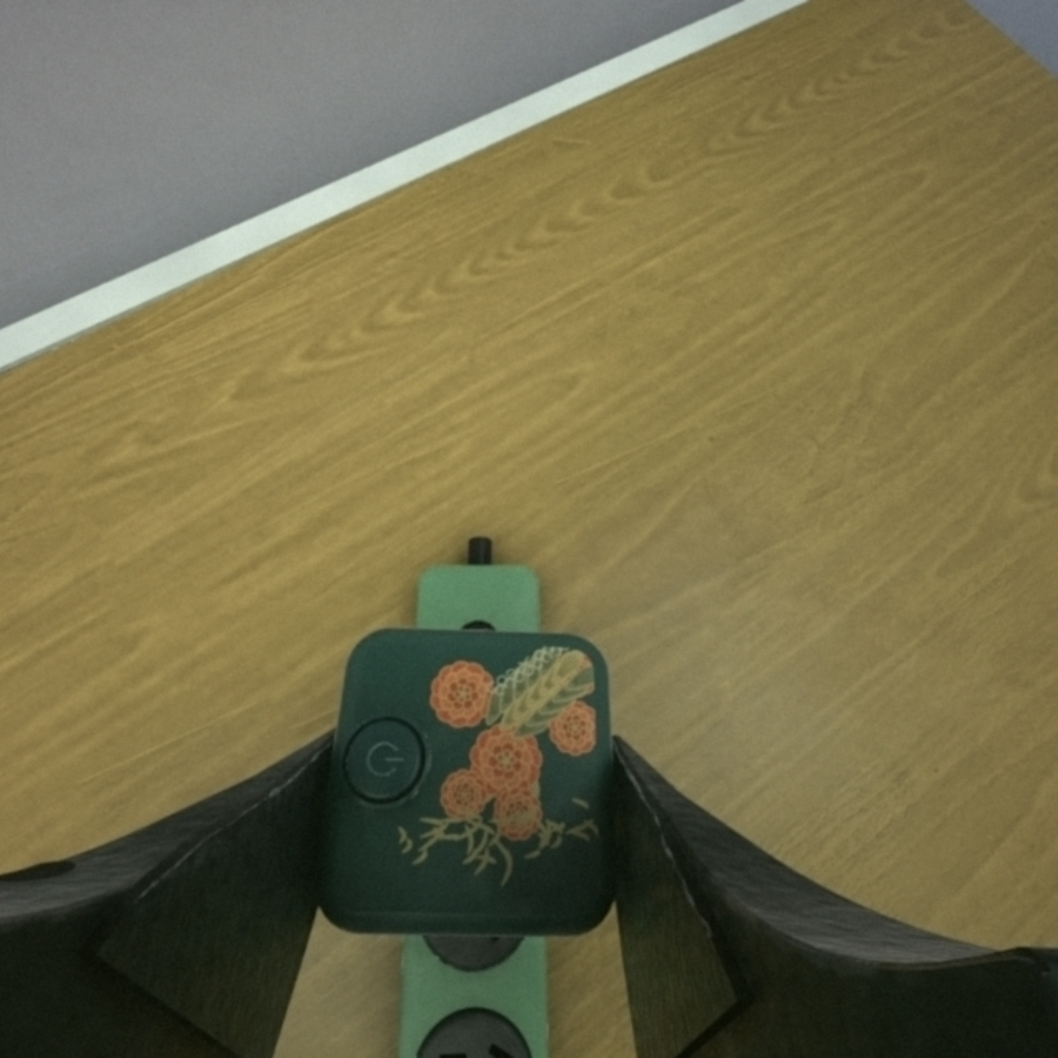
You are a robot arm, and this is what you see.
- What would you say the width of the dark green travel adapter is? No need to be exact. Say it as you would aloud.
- Six centimetres
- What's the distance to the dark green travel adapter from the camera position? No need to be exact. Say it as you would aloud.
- Eleven centimetres
